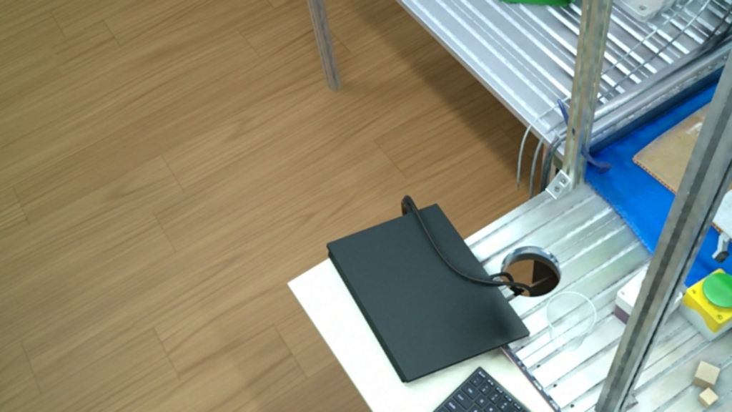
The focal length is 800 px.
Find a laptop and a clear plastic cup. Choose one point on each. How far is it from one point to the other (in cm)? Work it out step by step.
Laptop: at (444, 318), depth ≈ 130.4 cm
Clear plastic cup: at (570, 322), depth ≈ 128.4 cm
Difference in the image plane ≈ 20.1 cm
Depth difference = 130.4 - 128.4 = 2.0 cm
Straight-line distance = sqrt(difference in the image plane^2 + depth difference^2) = sqrt(20.1^2 + 2.0^2) = 20.2 cm
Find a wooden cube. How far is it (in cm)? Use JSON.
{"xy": [703, 373], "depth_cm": 118.9}
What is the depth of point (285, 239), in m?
2.37
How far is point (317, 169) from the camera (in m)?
2.51
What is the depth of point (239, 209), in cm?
246.0
